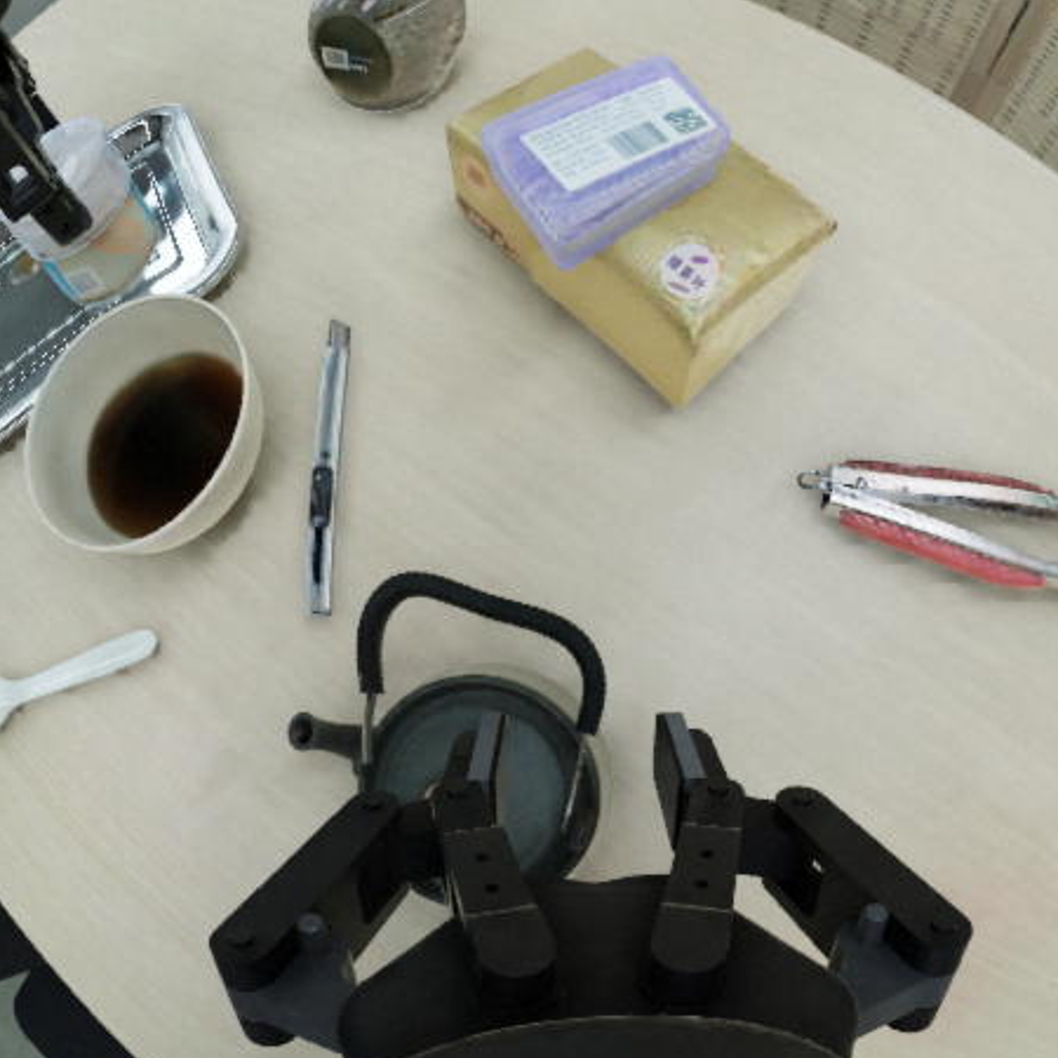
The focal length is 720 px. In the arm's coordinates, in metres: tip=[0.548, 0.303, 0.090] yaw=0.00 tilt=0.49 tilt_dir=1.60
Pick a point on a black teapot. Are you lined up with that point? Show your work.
Black teapot: pixel (588, 746)
Going straight down, the gripper lands at: (581, 749)
Error right in the image ≈ 0.003 m
Error up in the image ≈ 0.000 m
Image right, in the arm's axes = (cos(yaw), sin(yaw)) = (cos(0.00), sin(0.00)) = (1.000, 0.000)
Image up, in the arm's axes = (-sin(yaw), cos(yaw)) = (0.000, 1.000)
Move = error right × image right + error up × image up = 0.003 × (1.000, 0.000) + 0.000 × (0.000, 1.000) = (0.003, 0.000) m
Goal = tip + move = (0.548, 0.303) + (0.003, 0.000) = (0.551, 0.303) m
Length of the move = √(0.003² + 0.000²) = 0.003 m
Lined up (within 0.02 m)? 0.003 < 0.02, so yes
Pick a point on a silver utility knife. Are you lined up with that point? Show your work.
Silver utility knife: pixel (325, 431)
Going straight down, the gripper lands at: (581, 749)
Error right in the image ≈ -0.114 m
Error up in the image ≈ 0.136 m
Image right, in the arm's axes = (cos(yaw), sin(yaw)) = (cos(0.00), sin(0.00)) = (1.000, 0.000)
Image up, in the arm's axes = (-sin(yaw), cos(yaw)) = (0.000, 1.000)
Move = error right × image right + error up × image up = -0.114 × (1.000, 0.000) + 0.136 × (0.000, 1.000) = (-0.114, 0.136) m
Goal = tip + move = (0.548, 0.303) + (-0.114, 0.136) = (0.434, 0.439) m
Length of the move = √((-0.114)² + 0.136²) = 0.177 m
Lined up (within 0.02 m)? 0.177 ≥ 0.02, so no
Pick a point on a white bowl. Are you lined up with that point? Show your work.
White bowl: pixel (142, 419)
Going straight down, the gripper lands at: (581, 749)
Error right in the image ≈ -0.207 m
Error up in the image ≈ 0.140 m
Image right, in the arm's axes = (cos(yaw), sin(yaw)) = (cos(0.00), sin(0.00)) = (1.000, 0.000)
Image up, in the arm's axes = (-sin(yaw), cos(yaw)) = (0.000, 1.000)
Move = error right × image right + error up × image up = -0.207 × (1.000, 0.000) + 0.140 × (0.000, 1.000) = (-0.207, 0.140) m
Goal = tip + move = (0.548, 0.303) + (-0.207, 0.140) = (0.341, 0.443) m
Length of the move = √((-0.207)² + 0.140²) = 0.250 m
Lined up (within 0.02 m)? 0.250 ≥ 0.02, so no
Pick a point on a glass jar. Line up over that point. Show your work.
Glass jar: pixel (410, 31)
Going straight down, the gripper lands at: (581, 749)
Error right in the image ≈ -0.086 m
Error up in the image ≈ 0.357 m
Image right, in the arm's axes = (cos(yaw), sin(yaw)) = (cos(0.00), sin(0.00)) = (1.000, 0.000)
Image up, in the arm's axes = (-sin(yaw), cos(yaw)) = (0.000, 1.000)
Move = error right × image right + error up × image up = -0.086 × (1.000, 0.000) + 0.357 × (0.000, 1.000) = (-0.086, 0.357) m
Goal = tip + move = (0.548, 0.303) + (-0.086, 0.357) = (0.462, 0.660) m
Length of the move = √((-0.086)² + 0.357²) = 0.367 m
Lined up before the move (within 0.02 m)? 0.367 ≥ 0.02, so no
